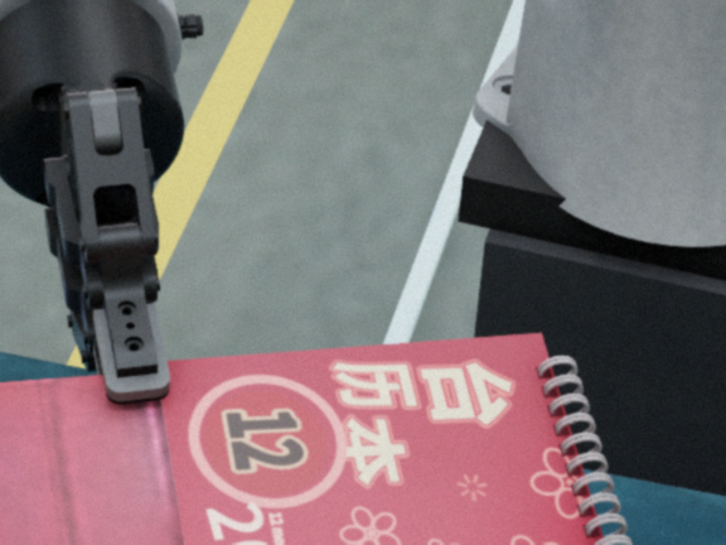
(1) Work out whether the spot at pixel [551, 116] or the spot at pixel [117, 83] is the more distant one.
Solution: the spot at pixel [551, 116]
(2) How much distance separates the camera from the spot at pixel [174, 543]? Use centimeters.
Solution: approximately 78.1cm
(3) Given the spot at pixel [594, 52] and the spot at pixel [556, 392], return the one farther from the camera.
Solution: the spot at pixel [594, 52]
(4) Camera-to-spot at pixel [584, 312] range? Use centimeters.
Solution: approximately 109.8cm
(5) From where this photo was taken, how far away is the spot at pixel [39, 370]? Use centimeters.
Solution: approximately 100.5cm
